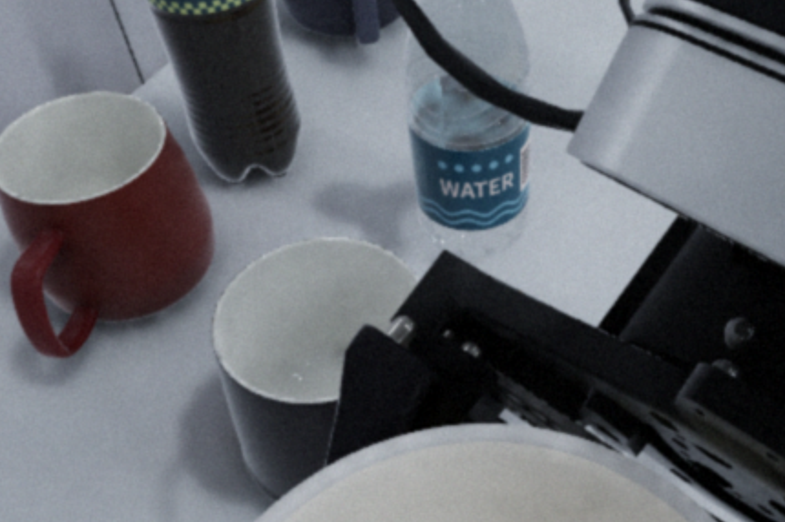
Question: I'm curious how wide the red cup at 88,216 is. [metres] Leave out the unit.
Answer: 0.086

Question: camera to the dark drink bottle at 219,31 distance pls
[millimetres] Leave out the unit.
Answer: 435

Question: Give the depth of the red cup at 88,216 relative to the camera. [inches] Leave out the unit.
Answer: 15.6

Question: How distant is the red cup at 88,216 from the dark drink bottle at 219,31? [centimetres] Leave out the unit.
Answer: 11.1

